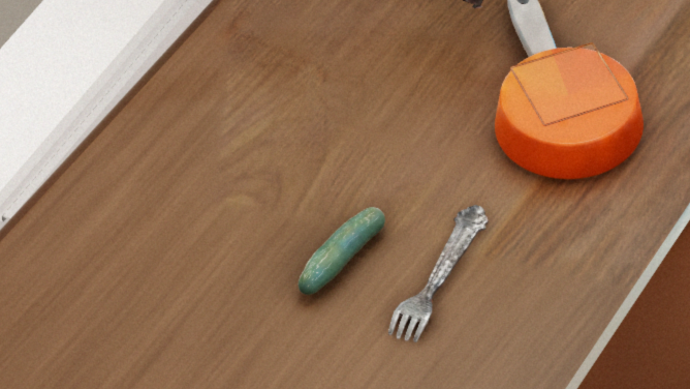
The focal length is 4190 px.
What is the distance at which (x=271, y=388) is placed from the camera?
2.45m

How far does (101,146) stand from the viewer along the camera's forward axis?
259.7cm

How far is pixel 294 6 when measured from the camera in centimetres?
267.5

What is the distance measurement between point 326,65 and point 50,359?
29.0cm

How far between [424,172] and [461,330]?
13.4 cm

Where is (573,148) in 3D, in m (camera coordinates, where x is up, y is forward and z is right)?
(0.028, 2.534, 0.138)

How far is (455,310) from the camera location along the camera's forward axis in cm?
248.1

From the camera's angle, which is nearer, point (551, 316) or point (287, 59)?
point (551, 316)

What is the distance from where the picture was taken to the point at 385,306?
97.90 inches

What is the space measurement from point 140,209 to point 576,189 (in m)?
0.27

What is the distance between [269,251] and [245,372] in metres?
0.10

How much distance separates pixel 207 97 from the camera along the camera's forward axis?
103.20 inches

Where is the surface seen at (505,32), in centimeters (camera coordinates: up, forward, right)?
(10.2, 264.6, 10.1)

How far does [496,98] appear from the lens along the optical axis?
2.60m

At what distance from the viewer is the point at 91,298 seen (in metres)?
2.51

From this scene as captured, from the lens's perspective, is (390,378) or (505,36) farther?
(505,36)

